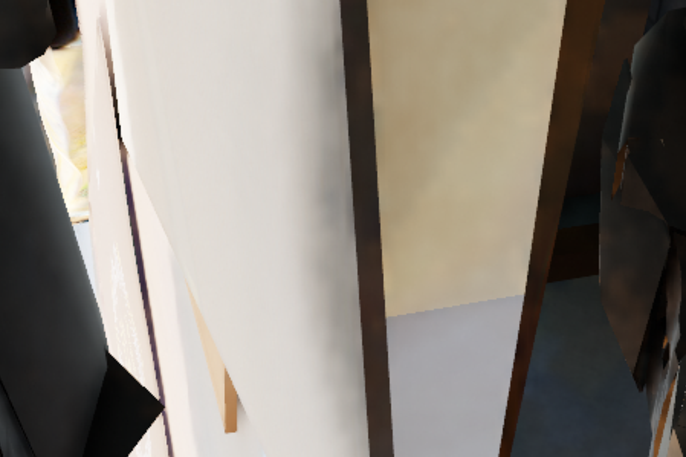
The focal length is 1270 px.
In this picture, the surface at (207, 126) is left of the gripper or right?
My answer: left.
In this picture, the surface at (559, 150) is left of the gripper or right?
My answer: right.
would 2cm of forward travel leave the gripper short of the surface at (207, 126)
Yes
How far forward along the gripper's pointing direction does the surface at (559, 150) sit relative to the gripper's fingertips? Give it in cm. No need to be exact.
Roughly 13cm.
